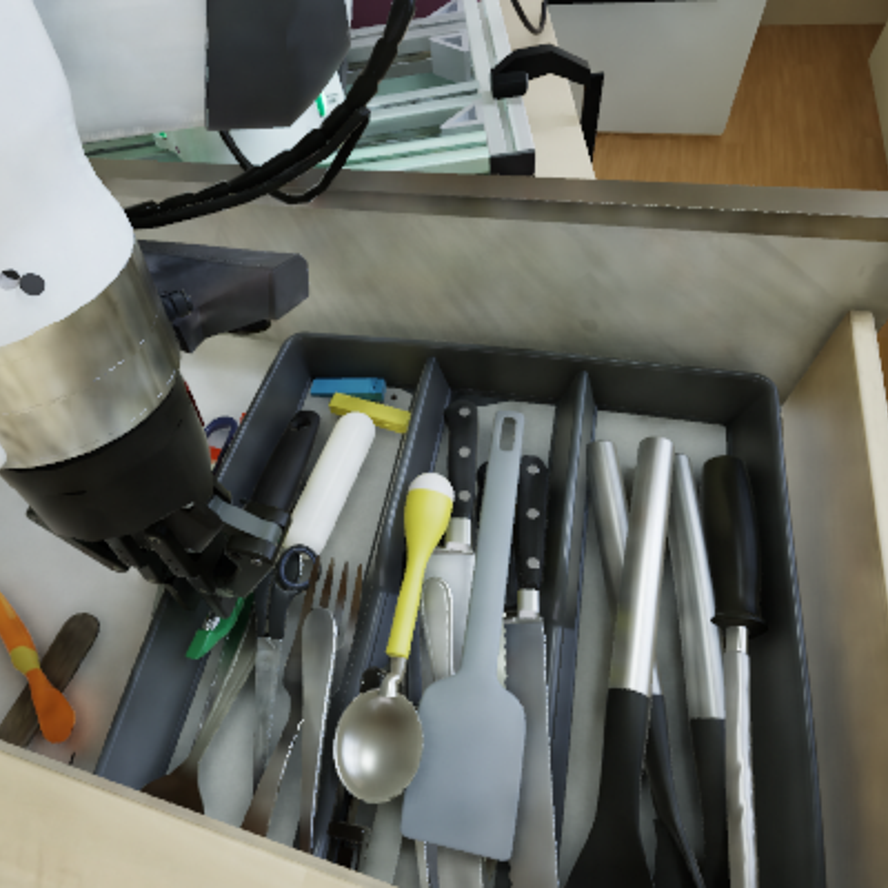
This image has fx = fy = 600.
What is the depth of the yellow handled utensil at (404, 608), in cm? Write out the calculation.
Actual size ≈ 18.1 cm
Edges: (366, 803), (432, 473)
Size in pixels = √((432 - 366)² + (803 - 473)²) = 337 px
Distance = focal length · actual size / size in pixels = 600 · 18.1 / 337 = 32.2 cm
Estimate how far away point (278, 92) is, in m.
0.203
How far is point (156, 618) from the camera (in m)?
0.347
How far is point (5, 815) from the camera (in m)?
0.172
